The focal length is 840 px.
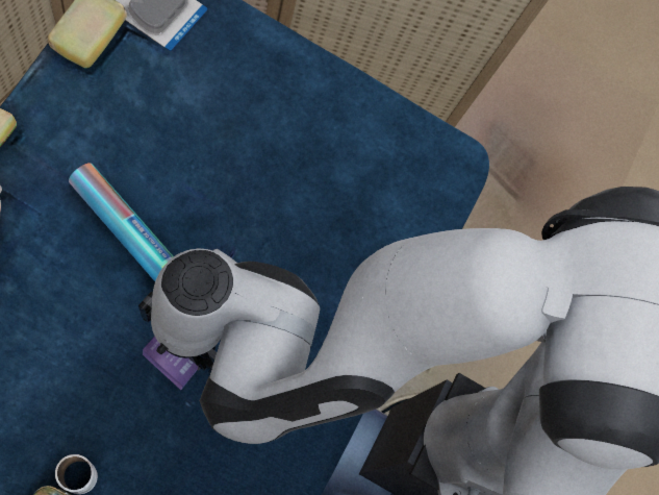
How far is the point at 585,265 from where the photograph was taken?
63.0cm

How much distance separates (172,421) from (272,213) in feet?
1.156

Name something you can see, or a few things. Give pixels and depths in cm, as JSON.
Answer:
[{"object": "blue cylindrical package", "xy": [130, 226], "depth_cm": 122.3}]

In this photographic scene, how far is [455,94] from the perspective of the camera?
2091 millimetres

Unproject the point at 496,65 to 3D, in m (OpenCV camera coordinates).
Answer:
(0.382, -0.417, 1.934)

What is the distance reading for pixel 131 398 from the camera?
1.193 m

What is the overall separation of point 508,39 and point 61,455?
1259 millimetres

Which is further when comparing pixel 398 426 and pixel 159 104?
pixel 398 426

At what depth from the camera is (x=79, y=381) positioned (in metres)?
1.186

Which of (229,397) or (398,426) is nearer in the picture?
(229,397)

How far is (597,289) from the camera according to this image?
61.7 cm

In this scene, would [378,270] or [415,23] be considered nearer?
[378,270]

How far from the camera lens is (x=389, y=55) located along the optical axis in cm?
199.3

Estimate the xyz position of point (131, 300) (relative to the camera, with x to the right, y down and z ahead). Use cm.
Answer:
(-29.1, 7.8, 123.6)

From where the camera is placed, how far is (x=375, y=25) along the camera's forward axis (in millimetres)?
1894

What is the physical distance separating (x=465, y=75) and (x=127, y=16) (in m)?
0.910

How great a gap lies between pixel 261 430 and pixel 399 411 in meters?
0.706

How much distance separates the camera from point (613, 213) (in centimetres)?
63.9
